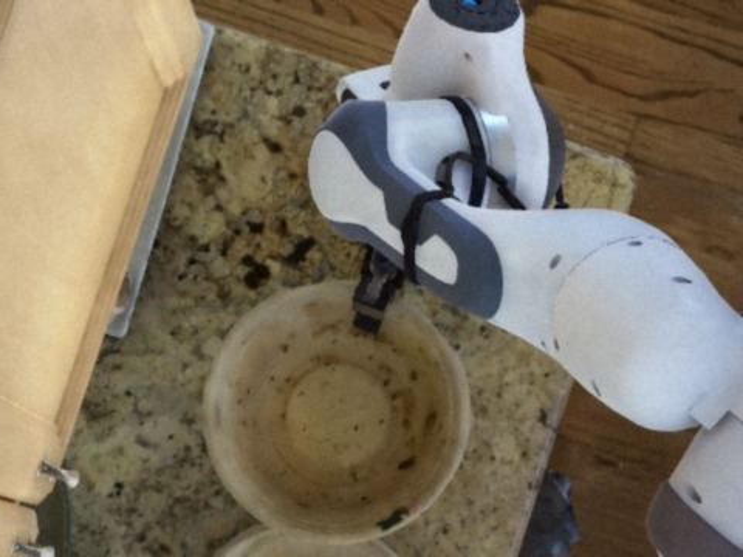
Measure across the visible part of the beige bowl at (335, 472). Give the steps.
Actual span ≈ 20.7 cm
Opposite edges: (241, 318), (429, 505)
Span in pixels = √((429 - 241)² + (505 - 318)²) = 265 px
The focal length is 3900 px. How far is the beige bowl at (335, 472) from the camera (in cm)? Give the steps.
Distance = focal length × actual span / span in pixels = 3900 × 20.7 / 265 = 304.6 cm
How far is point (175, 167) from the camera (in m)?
3.198
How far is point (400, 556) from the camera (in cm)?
316.5
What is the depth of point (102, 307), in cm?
263.9
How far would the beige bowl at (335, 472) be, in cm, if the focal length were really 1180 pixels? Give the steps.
Distance = focal length × actual span / span in pixels = 1180 × 20.7 / 265 = 92.2 cm
